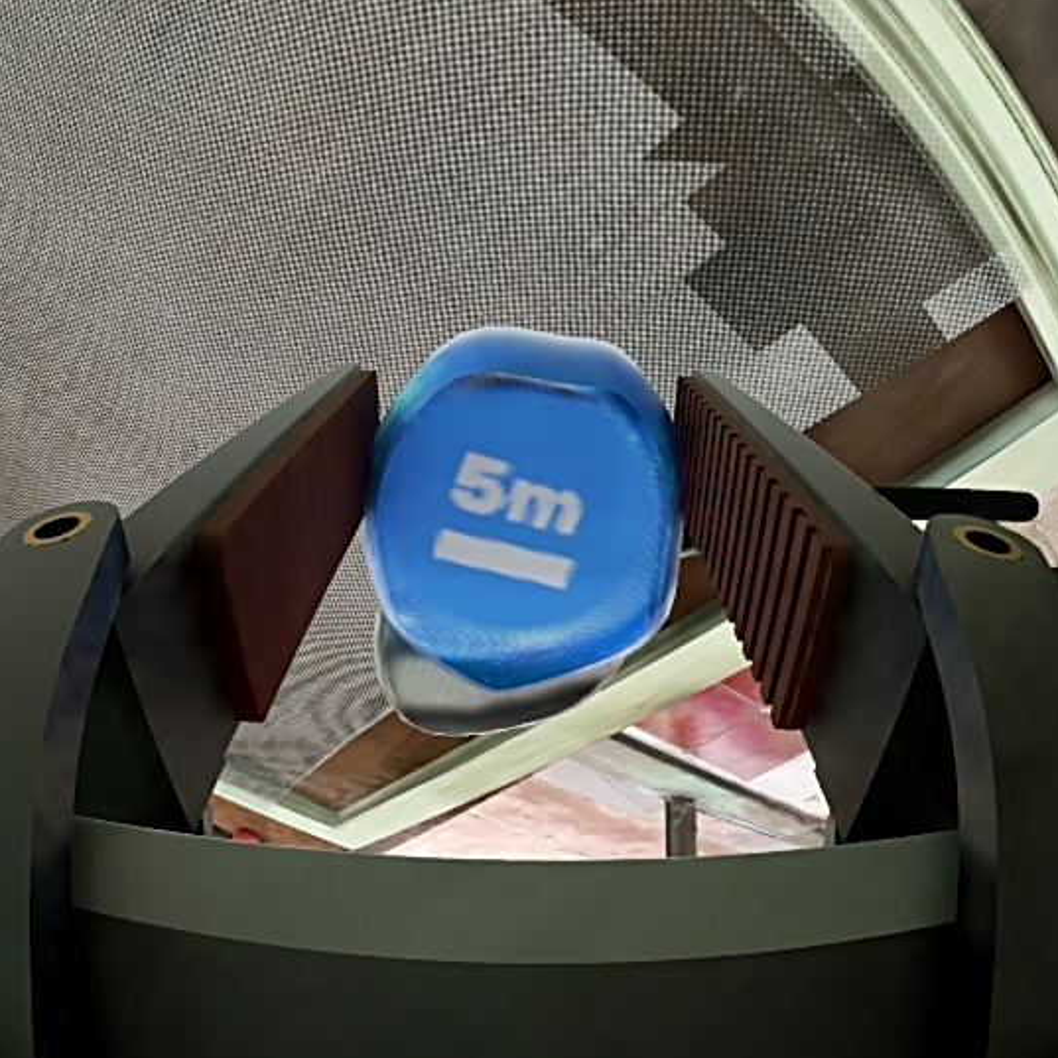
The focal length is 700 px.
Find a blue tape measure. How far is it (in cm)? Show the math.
Pixel: (517, 546)
Edge pixels: (362, 544), (685, 506)
Size in pixels = sqrt((685 - 362)^2 + (544 - 506)^2) = 325 px
True size: about 5.4 cm
Distance from the camera = focal length * true size / size in pixels = 700 * 5.4 / 325 = 11.6 cm
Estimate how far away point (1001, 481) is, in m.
0.263
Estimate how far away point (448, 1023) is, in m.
0.021
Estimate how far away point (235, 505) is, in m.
0.063
